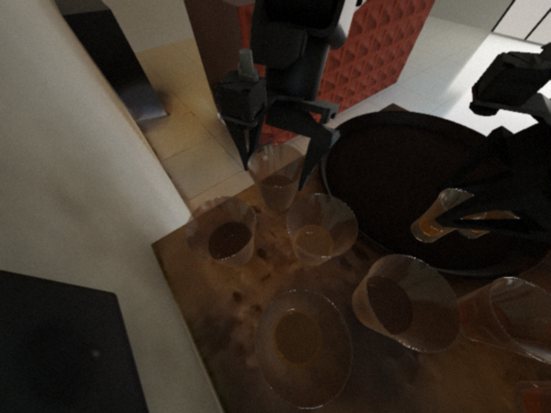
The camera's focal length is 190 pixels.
Which is further into the scene, the point at (228, 64) or the plain glass seen at (218, 223)? -> The point at (228, 64) sits farther back.
Does the point at (256, 249) appear closer to the camera than the point at (308, 37) in this picture? -> no
Give the 3D distance separating the point at (278, 98) and the plain glass seen at (218, 223). -> Around 17.1 centimetres, point to point.
In this picture, how far from the camera is the point at (272, 57)? -> Estimated at 16.3 centimetres.
The point at (433, 264) — depth? -> That's 26.2 centimetres.
